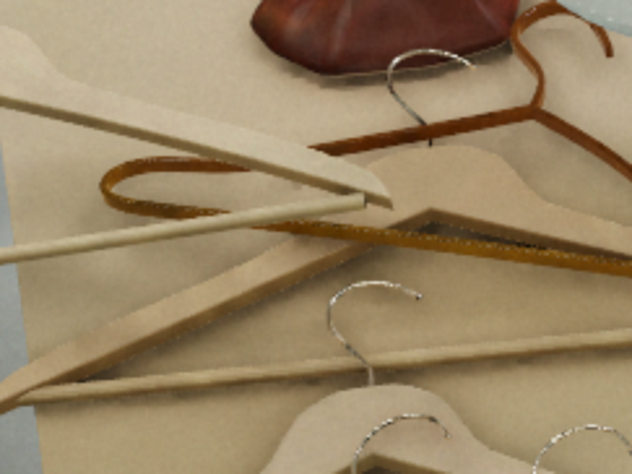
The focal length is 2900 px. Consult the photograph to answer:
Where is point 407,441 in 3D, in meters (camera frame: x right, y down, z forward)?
(0.044, 0.098, 1.394)

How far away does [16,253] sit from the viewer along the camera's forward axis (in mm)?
1445

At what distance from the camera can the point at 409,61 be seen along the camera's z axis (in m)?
1.594

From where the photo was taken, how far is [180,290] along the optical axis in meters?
1.515

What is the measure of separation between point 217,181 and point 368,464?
0.768ft

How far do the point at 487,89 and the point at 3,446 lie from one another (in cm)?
98.5

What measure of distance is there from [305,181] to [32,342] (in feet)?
0.575

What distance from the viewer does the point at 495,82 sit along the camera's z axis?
1.587 m

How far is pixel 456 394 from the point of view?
1433 mm

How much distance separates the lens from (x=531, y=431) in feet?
4.620

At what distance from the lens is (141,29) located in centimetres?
166.6

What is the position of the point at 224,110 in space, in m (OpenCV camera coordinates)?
(-0.050, -0.070, 1.607)

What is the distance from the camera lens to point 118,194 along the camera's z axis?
5.163 ft

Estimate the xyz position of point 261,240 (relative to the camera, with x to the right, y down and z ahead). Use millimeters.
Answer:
(-29, 2, 1530)

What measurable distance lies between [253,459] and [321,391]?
0.052 metres

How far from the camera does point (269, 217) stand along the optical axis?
1430 millimetres
